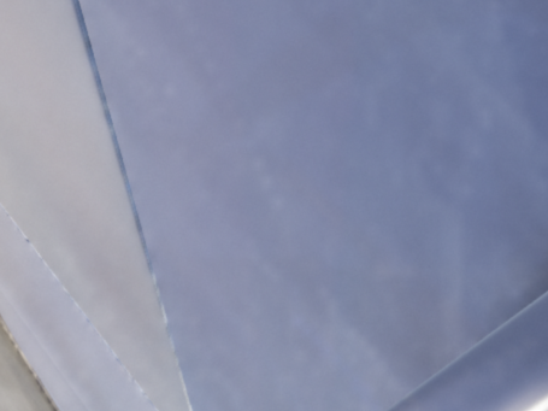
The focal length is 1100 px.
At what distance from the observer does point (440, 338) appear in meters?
0.105

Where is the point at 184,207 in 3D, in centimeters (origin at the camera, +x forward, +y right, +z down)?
(16.1, -1.3, 0.0)

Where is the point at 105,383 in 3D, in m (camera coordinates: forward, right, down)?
(0.511, -0.078, 0.082)

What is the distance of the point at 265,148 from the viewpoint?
11.6cm

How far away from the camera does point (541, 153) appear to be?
71mm

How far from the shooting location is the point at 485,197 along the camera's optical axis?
0.264ft

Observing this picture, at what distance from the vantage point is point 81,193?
23.9 centimetres

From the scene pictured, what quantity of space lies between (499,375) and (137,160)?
113mm

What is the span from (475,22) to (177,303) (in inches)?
5.87

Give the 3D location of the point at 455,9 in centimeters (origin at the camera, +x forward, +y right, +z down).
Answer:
(6.9, 1.1, -1.2)

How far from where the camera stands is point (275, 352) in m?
0.167

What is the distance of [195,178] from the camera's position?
147mm

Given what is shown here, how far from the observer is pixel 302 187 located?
11.3 cm

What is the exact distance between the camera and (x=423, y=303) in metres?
0.103

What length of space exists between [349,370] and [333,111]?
2.05 inches
